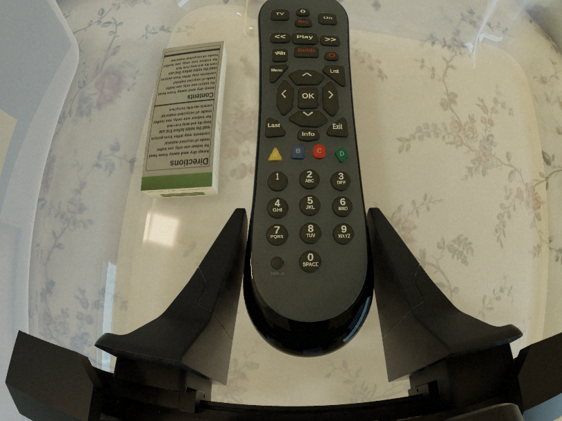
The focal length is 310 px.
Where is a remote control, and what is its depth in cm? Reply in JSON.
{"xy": [302, 265], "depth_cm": 11.0}
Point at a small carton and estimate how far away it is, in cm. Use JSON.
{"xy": [180, 121], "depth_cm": 17.9}
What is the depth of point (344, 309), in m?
0.11
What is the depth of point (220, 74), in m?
0.19
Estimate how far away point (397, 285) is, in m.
0.10
